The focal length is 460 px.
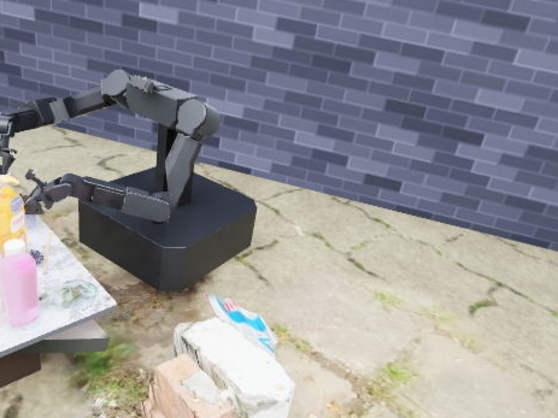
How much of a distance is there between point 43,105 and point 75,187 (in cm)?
50.6

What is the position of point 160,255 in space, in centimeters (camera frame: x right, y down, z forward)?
(-44.8, 17.8, 173.6)

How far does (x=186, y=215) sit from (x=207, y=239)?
17.7cm

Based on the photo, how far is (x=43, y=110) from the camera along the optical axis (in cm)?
182.7

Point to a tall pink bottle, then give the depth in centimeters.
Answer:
(23, 280), 115.4 centimeters

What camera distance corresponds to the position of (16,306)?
1177 mm

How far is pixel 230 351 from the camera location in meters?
1.391

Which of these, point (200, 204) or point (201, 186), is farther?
point (201, 186)

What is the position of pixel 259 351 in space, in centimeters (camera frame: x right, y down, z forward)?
(-6.0, 43.4, 141.2)

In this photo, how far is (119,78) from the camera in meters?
1.780

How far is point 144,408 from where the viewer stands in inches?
53.36

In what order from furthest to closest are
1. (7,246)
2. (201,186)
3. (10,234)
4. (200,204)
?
(201,186), (200,204), (10,234), (7,246)

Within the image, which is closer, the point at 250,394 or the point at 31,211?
the point at 250,394

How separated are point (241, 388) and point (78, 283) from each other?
57.2cm

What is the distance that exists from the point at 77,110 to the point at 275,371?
130.6 cm

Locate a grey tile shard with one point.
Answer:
[198,384]

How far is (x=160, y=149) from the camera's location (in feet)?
6.352

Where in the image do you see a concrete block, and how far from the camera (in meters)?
(251, 392), 1.274 meters

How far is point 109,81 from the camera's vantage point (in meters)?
1.796

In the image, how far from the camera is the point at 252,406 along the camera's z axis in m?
1.244
